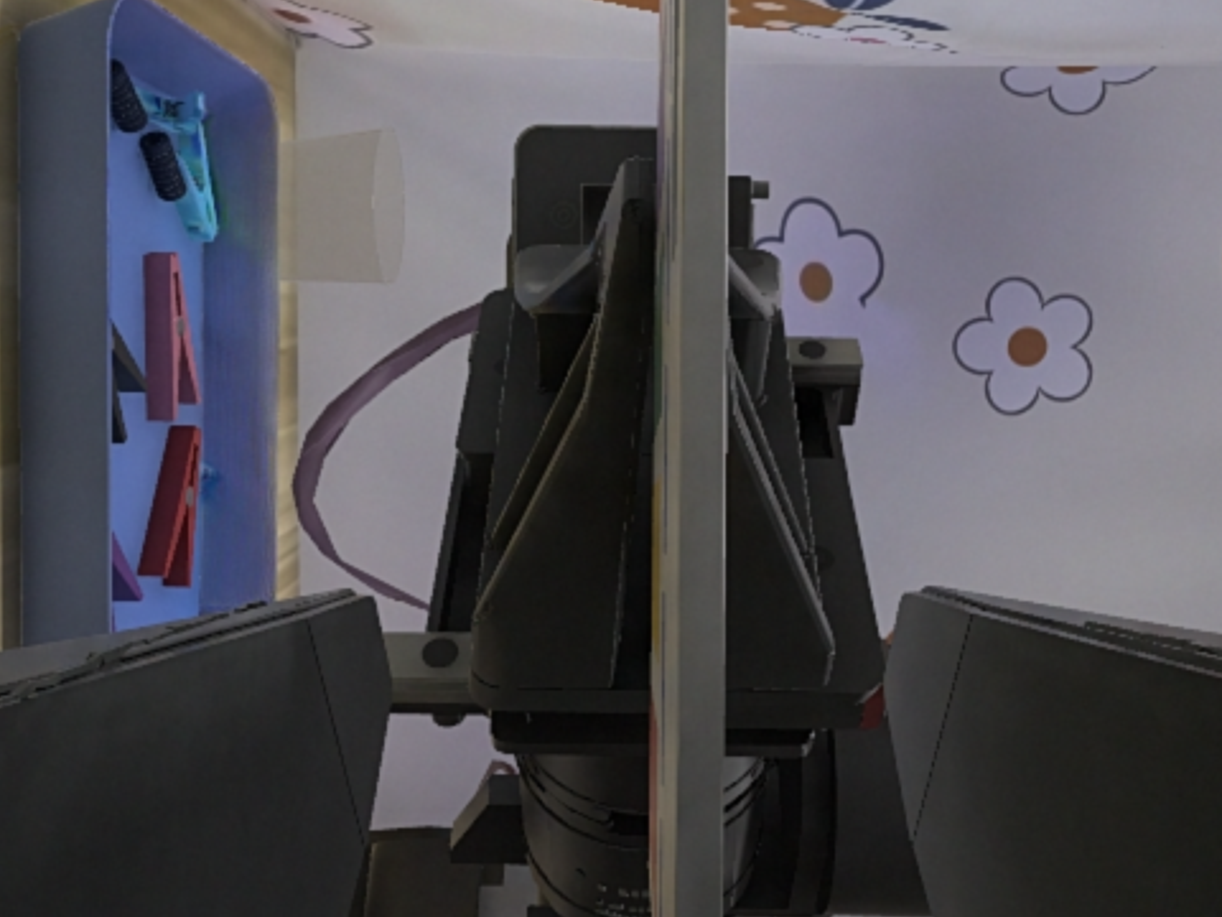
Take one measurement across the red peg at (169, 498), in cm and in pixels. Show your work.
True size ≈ 7.1 cm
Endpoints: (164, 585), (175, 425)
Size in pixels = √((175 - 164)² + (585 - 425)²) = 160 px
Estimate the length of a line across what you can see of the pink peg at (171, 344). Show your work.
True size ≈ 7.1 cm
Endpoints: (169, 252), (173, 419)
Size in pixels = √((173 - 169)² + (419 - 252)²) = 167 px
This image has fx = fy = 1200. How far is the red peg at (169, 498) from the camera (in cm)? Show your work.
Distance = focal length × true size / size in pixels = 1200 × 7.1 / 160 = 53.2 cm
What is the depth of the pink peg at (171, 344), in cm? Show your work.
Distance = focal length × true size / size in pixels = 1200 × 7.1 / 167 = 51.0 cm
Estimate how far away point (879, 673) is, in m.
0.177
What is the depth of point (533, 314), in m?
0.206
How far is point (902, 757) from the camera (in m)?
0.092
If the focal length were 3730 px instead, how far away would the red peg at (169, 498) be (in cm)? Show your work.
Distance = focal length × true size / size in pixels = 3730 × 7.1 / 160 = 165.5 cm
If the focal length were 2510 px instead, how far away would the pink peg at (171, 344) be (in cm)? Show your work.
Distance = focal length × true size / size in pixels = 2510 × 7.1 / 167 = 106.7 cm
